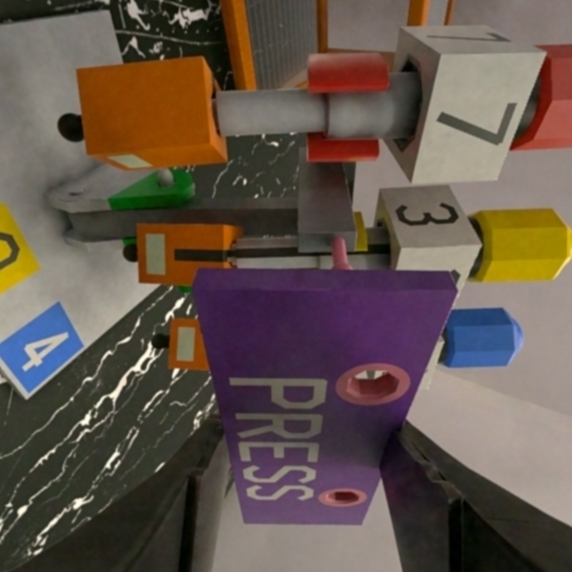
**What's the distance from my viewpoint to the white cube numbered seven located at 473,99? Report lengths in cm. Format: JSON**
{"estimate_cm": 13.6}

**Of the surface at 9,160 and the sign board located at 246,318, which lies nearer to the camera? Format: JSON**
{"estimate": "sign board located at 246,318"}

**How much is the distance from the white cube numbered seven located at 473,99 to the orange box located at 150,98? Report lengths in cm. Format: JSON**
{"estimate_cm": 11.4}

**camera to the surface at 95,486 distance pls
Report lengths in cm. Format: JSON**
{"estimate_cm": 34.5}

